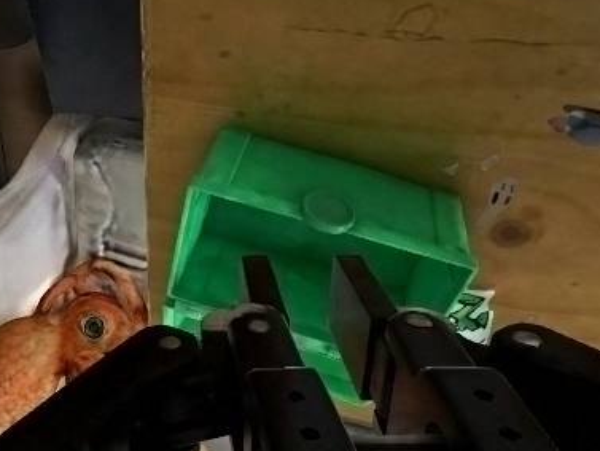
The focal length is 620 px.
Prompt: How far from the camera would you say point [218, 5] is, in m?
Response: about 0.300 metres

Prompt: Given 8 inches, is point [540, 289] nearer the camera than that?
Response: no

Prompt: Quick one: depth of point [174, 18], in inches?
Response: about 12.0 inches

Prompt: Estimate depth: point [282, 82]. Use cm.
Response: about 31.9 centimetres

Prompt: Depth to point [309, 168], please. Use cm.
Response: about 32.8 centimetres

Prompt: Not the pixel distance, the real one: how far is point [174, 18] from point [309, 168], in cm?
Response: about 10.0 centimetres

